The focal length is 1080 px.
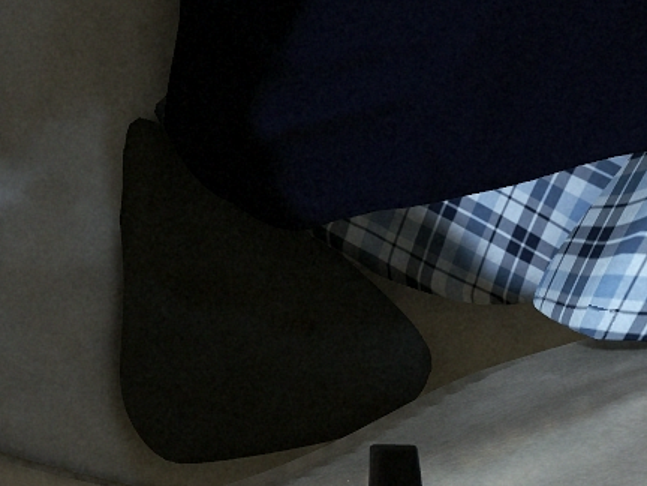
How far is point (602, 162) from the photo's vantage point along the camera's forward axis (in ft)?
1.532

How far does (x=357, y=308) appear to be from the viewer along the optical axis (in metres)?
0.490

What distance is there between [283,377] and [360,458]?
11.0 cm

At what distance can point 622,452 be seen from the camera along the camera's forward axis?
311mm

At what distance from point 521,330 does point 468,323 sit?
0.105 feet

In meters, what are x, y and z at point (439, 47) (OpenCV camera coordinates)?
(0.039, -0.066, 0.362)

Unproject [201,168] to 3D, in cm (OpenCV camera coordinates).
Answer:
(-4.9, -3.0, 43.9)

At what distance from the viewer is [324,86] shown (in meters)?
0.391

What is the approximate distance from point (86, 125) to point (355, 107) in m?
0.148

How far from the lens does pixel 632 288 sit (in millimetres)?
385

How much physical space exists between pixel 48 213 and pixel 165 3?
0.109m

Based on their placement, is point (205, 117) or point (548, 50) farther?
point (205, 117)

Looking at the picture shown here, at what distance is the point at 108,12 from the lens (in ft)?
1.500

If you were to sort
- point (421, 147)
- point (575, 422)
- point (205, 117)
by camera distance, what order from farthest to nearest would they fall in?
1. point (205, 117)
2. point (421, 147)
3. point (575, 422)

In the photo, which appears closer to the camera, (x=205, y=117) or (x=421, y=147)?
(x=421, y=147)

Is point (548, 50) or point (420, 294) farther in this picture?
point (420, 294)

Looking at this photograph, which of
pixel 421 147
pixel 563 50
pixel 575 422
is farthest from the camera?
pixel 421 147

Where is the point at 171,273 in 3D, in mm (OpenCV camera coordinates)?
(-69, 14, 499)

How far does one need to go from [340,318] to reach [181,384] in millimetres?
88

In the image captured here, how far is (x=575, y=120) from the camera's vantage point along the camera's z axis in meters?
0.363

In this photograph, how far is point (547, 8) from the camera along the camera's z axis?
347mm

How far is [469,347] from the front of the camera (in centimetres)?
58.1

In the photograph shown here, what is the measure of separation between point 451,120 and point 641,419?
12.1cm
